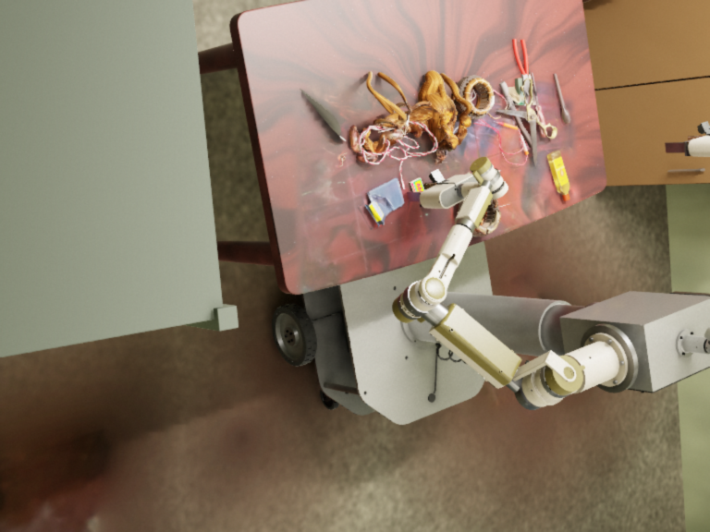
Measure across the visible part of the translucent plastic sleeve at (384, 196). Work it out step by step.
Physical span ≈ 7.8 cm
Edge pixels: (377, 186), (393, 210)
Span in pixels = √((393 − 377)² + (210 − 186)²) = 29 px
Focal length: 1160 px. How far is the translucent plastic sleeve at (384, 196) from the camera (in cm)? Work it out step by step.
Depth = focal length × physical span / span in pixels = 1160 × 7.8 / 29 = 312.0 cm
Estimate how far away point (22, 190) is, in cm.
135.8
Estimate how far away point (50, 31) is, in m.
1.371
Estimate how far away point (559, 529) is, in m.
4.454
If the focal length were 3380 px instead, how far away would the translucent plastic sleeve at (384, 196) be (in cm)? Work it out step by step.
Depth = focal length × physical span / span in pixels = 3380 × 7.8 / 29 = 909.1 cm
